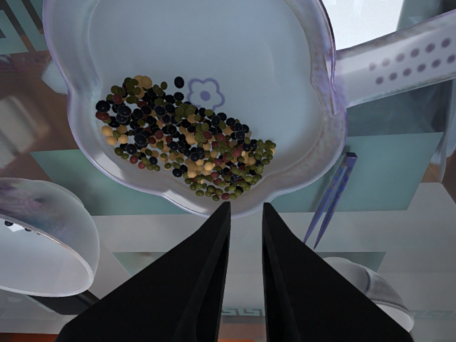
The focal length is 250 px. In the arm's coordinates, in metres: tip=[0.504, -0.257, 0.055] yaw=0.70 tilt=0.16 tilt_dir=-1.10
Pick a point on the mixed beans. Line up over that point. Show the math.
Mixed beans: at (168, 115)
Spot straight below the gripper: (252, 143)
Gap right in the picture ≈ -0.047 m
Gap up in the picture ≈ 0.022 m
Picture right, in the arm's axes = (cos(yaw), sin(yaw)) = (cos(0.70), sin(0.70)) = (0.765, 0.644)
Picture up, in the arm's axes = (-sin(yaw), cos(yaw)) = (-0.644, 0.765)
Move = gap right × picture right + gap up × picture up = -0.047 × (0.765, 0.644) + 0.022 × (-0.644, 0.765) = (-0.050, -0.013) m
Target = tip + move = (0.504, -0.257) + (-0.050, -0.013) = (0.454, -0.270) m
Length of the move = √((-0.050)² + (-0.013)²) = 0.052 m
Lined up before the move (within 0.02 m)? 0.052 ≥ 0.02, so no
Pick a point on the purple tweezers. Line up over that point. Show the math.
Purple tweezers: at (350, 162)
Spot straight below the gripper: (252, 143)
Gap right in the picture ≈ 0.066 m
Gap up in the picture ≈ -0.016 m
Picture right, in the arm's axes = (cos(yaw), sin(yaw)) = (cos(0.70), sin(0.70)) = (0.765, 0.644)
Picture up, in the arm's axes = (-sin(yaw), cos(yaw)) = (-0.644, 0.765)
Move = gap right × picture right + gap up × picture up = 0.066 × (0.765, 0.644) + (-0.016) × (-0.644, 0.765) = (0.061, 0.030) m
Target = tip + move = (0.504, -0.257) + (0.061, 0.030) = (0.565, -0.227) m
Length of the move = √(0.061² + 0.030²) = 0.068 m
Lined up before the move (within 0.02 m)? 0.068 ≥ 0.02, so no
